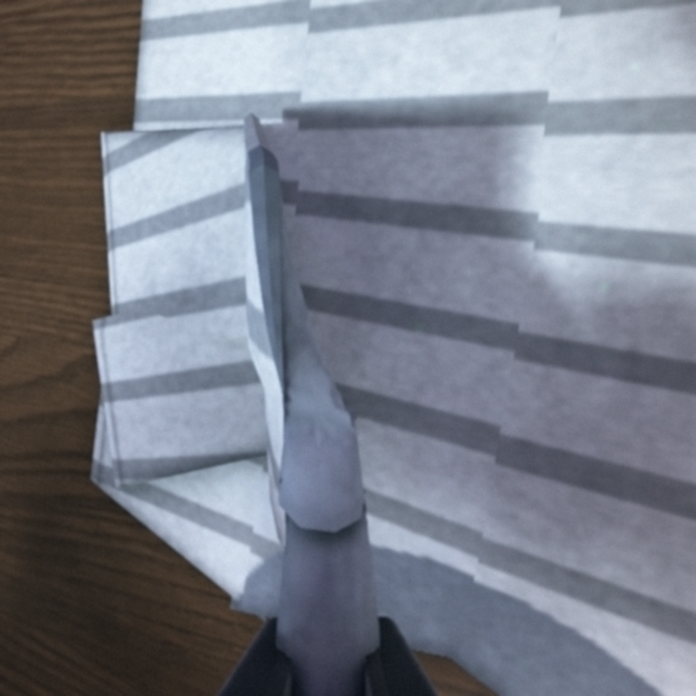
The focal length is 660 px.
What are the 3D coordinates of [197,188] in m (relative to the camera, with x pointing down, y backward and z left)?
(-0.047, -0.194, 0.044)

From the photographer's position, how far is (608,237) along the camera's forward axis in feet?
0.48

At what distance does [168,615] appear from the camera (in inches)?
9.07

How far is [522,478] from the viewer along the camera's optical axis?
6.25 inches

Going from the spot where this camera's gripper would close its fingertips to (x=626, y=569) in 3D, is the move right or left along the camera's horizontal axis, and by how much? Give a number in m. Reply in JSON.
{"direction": "right", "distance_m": 0.065}

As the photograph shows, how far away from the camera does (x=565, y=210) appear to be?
0.15m

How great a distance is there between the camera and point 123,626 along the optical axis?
243 mm

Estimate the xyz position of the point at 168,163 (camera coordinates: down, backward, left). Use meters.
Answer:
(-0.057, -0.203, 0.055)

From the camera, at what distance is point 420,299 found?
0.560 ft

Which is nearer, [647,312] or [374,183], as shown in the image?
[647,312]

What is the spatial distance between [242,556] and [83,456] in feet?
0.28

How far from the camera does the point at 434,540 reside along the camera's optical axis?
0.17 meters

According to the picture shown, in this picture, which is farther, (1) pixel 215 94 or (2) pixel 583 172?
(1) pixel 215 94

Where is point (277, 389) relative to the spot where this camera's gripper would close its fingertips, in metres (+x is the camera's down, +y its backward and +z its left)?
(-0.036, -0.019, 0.010)

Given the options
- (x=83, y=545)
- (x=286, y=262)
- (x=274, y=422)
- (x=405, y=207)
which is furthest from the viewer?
(x=83, y=545)

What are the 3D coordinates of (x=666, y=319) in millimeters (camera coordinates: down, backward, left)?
(-6, -141, -68)

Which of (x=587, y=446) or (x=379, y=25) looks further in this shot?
(x=379, y=25)

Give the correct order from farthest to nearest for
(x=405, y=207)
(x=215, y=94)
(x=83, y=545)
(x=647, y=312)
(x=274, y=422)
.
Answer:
(x=83, y=545) > (x=215, y=94) > (x=405, y=207) > (x=647, y=312) > (x=274, y=422)

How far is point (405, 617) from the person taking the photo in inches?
6.95

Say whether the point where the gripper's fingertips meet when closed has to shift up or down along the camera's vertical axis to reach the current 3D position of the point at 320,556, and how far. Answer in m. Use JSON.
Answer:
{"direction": "up", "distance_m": 0.018}

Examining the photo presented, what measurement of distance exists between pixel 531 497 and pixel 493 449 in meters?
0.01

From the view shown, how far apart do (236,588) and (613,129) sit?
0.548 ft

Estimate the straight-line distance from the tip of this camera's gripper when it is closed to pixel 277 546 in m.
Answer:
0.11

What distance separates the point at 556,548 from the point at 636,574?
0.02 m

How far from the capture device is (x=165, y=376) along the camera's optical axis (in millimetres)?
207

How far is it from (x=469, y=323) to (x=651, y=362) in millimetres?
42

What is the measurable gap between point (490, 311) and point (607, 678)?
88 millimetres
